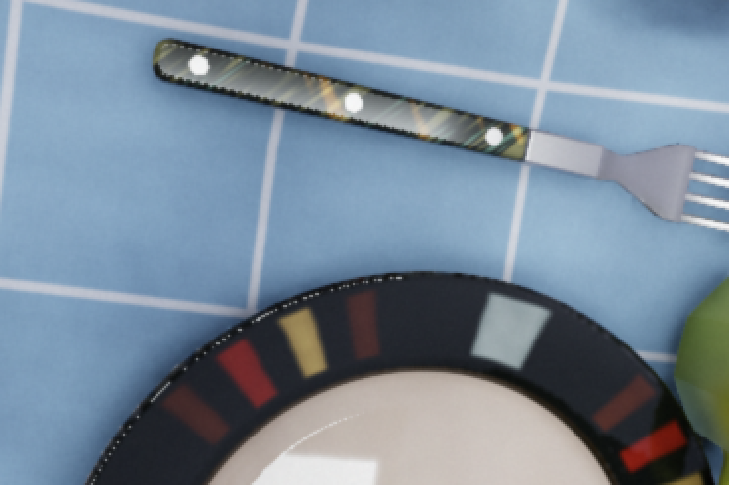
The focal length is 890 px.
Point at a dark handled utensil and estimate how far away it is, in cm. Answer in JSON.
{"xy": [262, 86], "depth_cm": 26.1}
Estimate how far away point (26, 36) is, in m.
0.25
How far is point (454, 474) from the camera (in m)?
0.29
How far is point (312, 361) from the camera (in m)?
0.27
